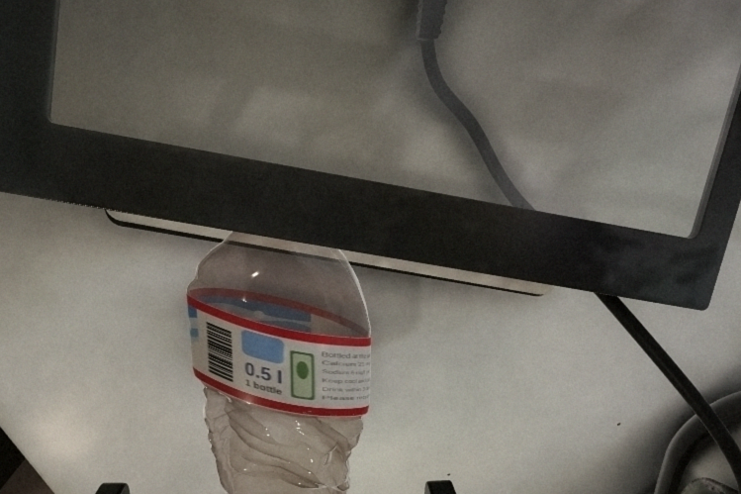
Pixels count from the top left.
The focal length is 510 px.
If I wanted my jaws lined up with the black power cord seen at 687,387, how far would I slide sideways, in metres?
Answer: It's 0.154 meters right.
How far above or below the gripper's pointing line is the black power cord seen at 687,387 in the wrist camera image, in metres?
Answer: I'd say 0.011 meters up.
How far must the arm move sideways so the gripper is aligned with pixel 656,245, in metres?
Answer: Estimate: 0.138 meters right.
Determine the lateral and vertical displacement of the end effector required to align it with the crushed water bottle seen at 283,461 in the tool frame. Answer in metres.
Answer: Move 0.003 meters left and 0.036 meters down.
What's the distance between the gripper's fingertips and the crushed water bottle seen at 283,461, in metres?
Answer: roughly 0.067 meters
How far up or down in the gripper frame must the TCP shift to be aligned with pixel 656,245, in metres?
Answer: Around 0.063 meters up, I think.
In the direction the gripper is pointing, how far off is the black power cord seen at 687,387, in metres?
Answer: Looks like 0.039 meters.
